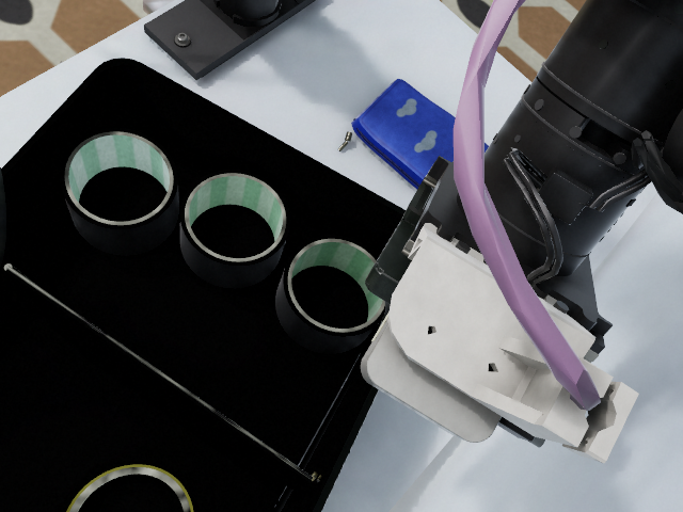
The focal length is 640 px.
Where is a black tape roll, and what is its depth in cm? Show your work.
Pixel: (213, 271)
Edge pixels: (235, 169), (235, 289)
Apparent size = 289 - 169 = 120 px
Real size ~ 9.8 cm
Depth = focal length * real size / apparent size = 640 * 9.8 / 120 = 52.3 cm
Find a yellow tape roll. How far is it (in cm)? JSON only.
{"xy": [174, 485], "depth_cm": 44.8}
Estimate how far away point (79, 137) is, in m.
0.502
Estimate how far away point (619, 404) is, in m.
0.156
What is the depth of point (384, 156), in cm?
62.3
